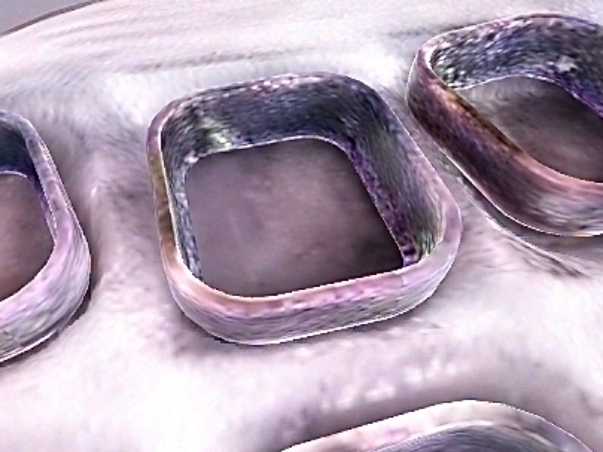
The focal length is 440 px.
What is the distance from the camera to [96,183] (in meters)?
0.073

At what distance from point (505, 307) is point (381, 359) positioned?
0.018 metres

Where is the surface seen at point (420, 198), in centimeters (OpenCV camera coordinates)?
(1.7, -0.4, 7.1)

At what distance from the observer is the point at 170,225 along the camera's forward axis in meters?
0.060

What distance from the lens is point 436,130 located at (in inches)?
3.48

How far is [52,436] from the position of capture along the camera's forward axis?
46mm

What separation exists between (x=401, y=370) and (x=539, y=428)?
0.016 meters

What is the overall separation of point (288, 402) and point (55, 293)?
0.034 metres

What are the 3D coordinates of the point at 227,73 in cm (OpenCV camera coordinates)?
(-1.6, -3.0, 9.2)

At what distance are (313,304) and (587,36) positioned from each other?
8.7 centimetres

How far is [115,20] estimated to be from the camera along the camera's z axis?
4.02 inches

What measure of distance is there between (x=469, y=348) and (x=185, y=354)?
0.037 m

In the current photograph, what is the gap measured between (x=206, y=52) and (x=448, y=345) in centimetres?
7.4

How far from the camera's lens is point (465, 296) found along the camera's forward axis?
6.4 cm

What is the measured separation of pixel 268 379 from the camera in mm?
54

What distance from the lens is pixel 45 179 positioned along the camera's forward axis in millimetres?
65

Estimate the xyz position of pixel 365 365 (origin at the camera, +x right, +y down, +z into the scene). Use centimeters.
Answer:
(0.8, 1.8, 5.7)

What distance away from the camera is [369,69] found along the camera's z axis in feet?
0.322
